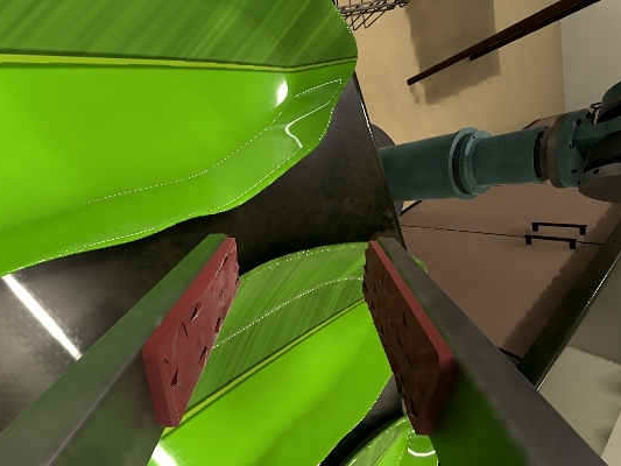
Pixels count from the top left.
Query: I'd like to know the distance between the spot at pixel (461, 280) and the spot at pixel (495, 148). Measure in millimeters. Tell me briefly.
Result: I get 409 millimeters.
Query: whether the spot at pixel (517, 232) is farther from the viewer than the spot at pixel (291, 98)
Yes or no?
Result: yes
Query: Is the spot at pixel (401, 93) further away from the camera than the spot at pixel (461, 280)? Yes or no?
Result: yes
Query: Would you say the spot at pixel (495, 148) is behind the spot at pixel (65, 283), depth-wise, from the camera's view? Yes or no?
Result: yes
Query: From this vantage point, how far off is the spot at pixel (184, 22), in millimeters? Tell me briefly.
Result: Close to 120 millimeters.
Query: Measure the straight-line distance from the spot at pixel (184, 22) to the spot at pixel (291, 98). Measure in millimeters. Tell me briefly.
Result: Around 63 millimeters.
